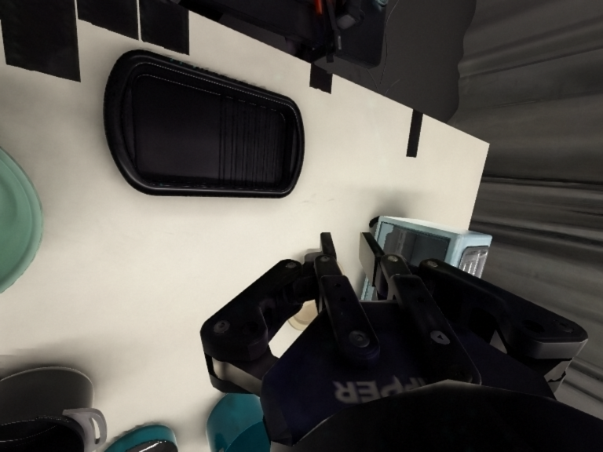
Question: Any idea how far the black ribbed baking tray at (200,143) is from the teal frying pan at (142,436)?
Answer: Best guess: 43.9 cm.

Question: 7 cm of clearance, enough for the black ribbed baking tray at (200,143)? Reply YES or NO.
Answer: NO

